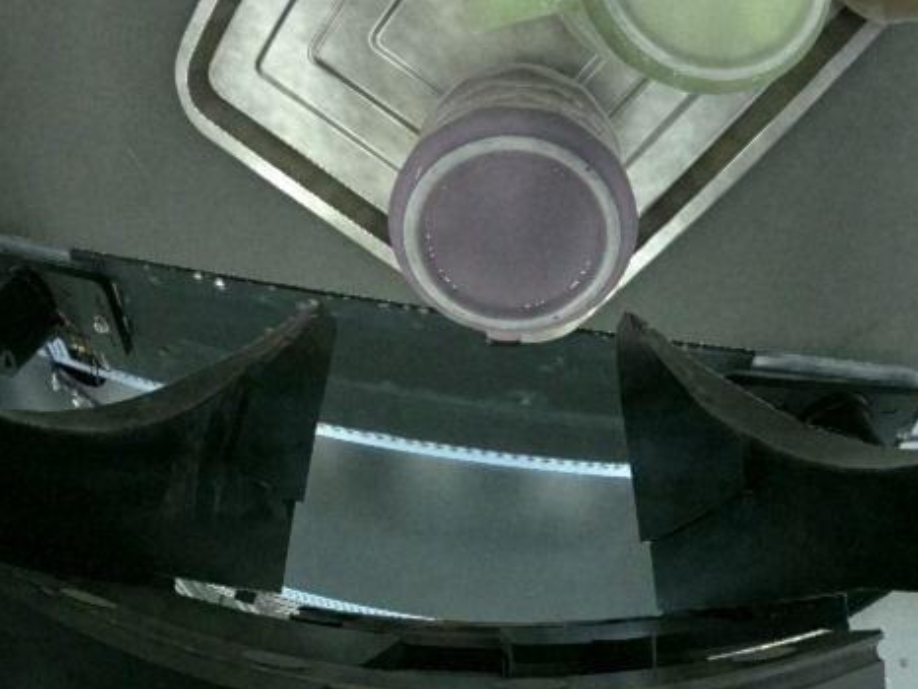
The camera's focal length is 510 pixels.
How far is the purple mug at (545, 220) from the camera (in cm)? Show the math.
Actual size ~ 7.9 cm
Edge pixels: (417, 139), (625, 271)
Size in the image = sqrt((625 - 417)**2 + (271 - 139)**2) = 246 px
Depth = focal length * actual size / size in the image = 510 * 7.9 / 246 = 16.4 cm
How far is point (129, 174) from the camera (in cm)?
24.9
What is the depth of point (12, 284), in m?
0.26
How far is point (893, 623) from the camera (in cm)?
15.2
